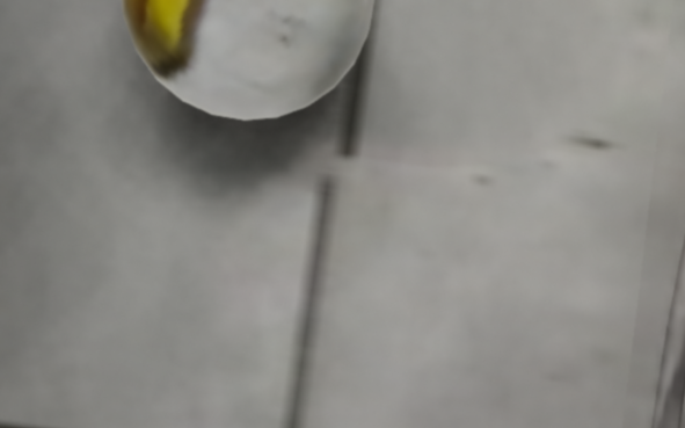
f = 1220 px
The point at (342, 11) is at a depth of 29.9 cm.
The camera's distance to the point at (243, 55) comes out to 29.3 cm.
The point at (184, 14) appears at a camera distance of 29.1 cm.
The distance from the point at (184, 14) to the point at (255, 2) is 1.7 cm.
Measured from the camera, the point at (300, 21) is 29.2 cm away.
